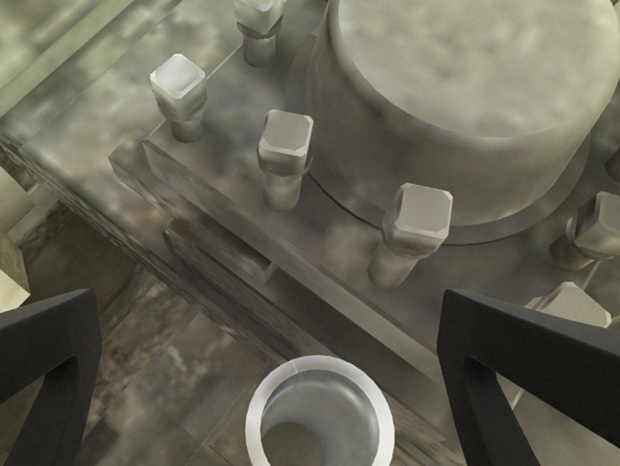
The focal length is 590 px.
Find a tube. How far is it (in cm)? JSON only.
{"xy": [340, 385], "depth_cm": 19.4}
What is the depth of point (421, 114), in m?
0.160
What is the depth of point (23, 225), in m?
0.416
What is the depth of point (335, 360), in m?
0.182
